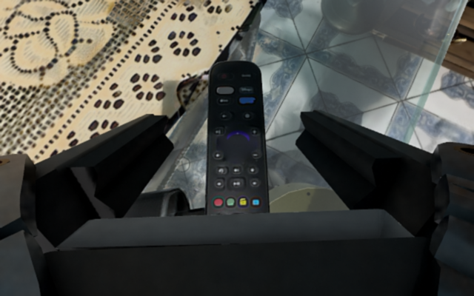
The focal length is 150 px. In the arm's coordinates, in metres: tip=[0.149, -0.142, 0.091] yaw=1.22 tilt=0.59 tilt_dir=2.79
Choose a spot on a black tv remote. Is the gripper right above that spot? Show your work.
Black tv remote: pixel (242, 138)
Going straight down, the gripper lands at: (234, 130)
Gap right in the image ≈ 0.007 m
Gap up in the image ≈ -0.007 m
Image right, in the arm's axes = (cos(yaw), sin(yaw)) = (cos(1.22), sin(1.22)) = (0.344, 0.939)
Image up, in the arm's axes = (-sin(yaw), cos(yaw)) = (-0.939, 0.344)
Move = gap right × image right + gap up × image up = 0.007 × (0.344, 0.939) + (-0.007) × (-0.939, 0.344) = (0.009, 0.004) m
New position = tip + move = (0.149, -0.142) + (0.009, 0.004) = (0.158, -0.138) m
Length of the move = √(0.009² + 0.004²) = 0.010 m
Lined up (within 0.02 m)? 0.010 < 0.02, so yes
